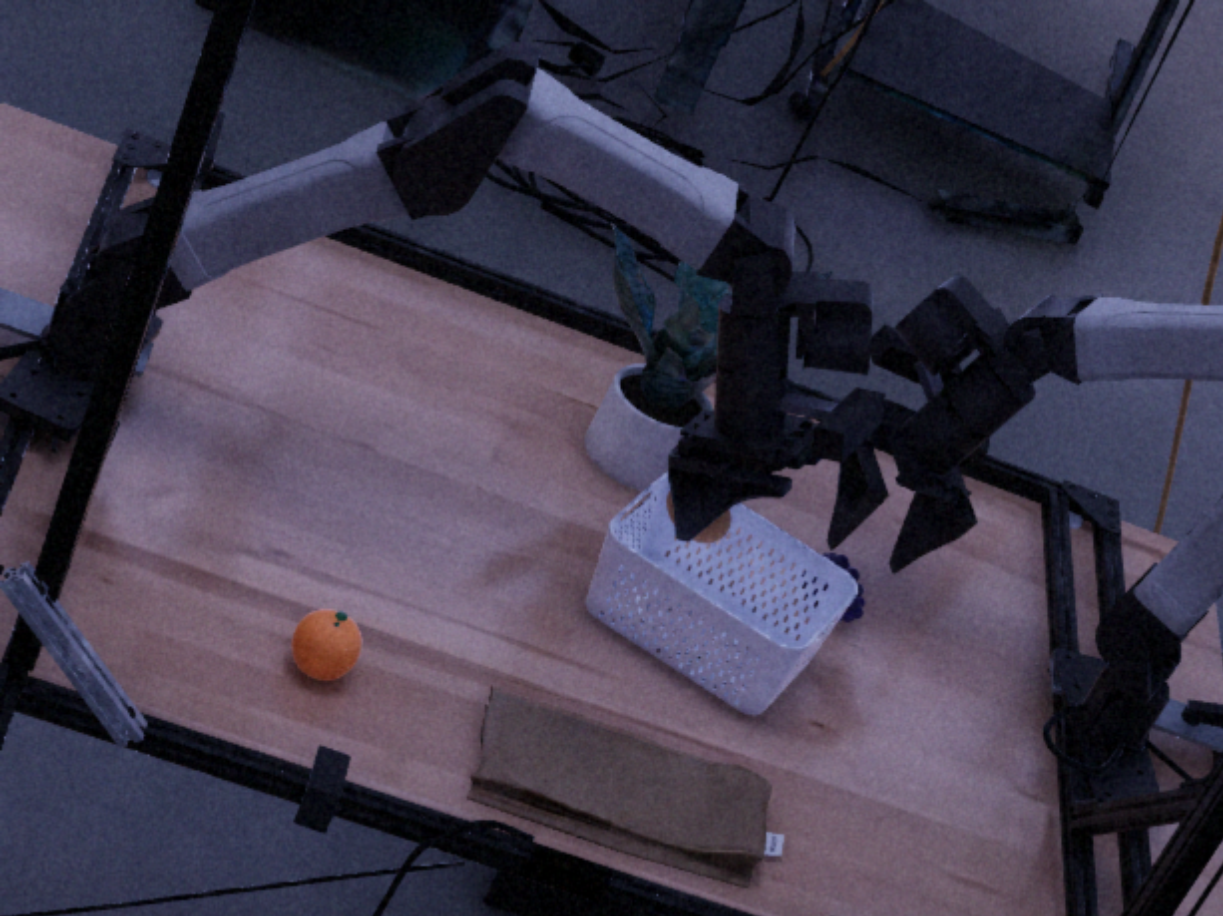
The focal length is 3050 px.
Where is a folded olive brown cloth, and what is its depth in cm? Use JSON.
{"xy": [695, 809], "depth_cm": 236.4}
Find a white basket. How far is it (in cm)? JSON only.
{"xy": [621, 551], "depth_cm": 245.6}
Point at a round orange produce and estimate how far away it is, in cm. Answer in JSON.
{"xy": [334, 637], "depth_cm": 228.9}
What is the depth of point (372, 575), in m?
2.439
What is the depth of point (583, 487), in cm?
264.9
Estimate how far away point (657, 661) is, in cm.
250.6
